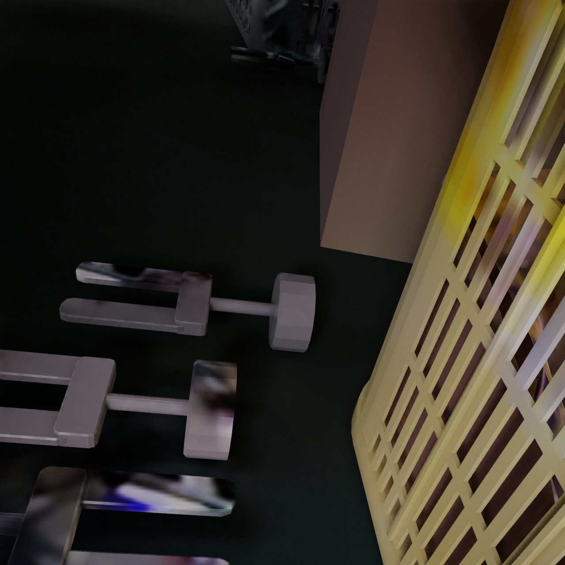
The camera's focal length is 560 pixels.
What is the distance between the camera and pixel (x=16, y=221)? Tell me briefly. Pixel (x=16, y=221) sits about 515 millimetres away.
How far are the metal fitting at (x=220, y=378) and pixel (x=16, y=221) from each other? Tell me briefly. It comes to 301 millimetres.
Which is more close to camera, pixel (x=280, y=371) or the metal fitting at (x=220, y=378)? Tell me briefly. The closer one is the metal fitting at (x=220, y=378).
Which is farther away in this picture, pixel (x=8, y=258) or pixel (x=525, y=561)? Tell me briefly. Pixel (x=8, y=258) sits farther back.
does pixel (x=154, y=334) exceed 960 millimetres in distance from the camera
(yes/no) no
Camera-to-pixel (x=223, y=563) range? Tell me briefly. Depth: 274 millimetres.
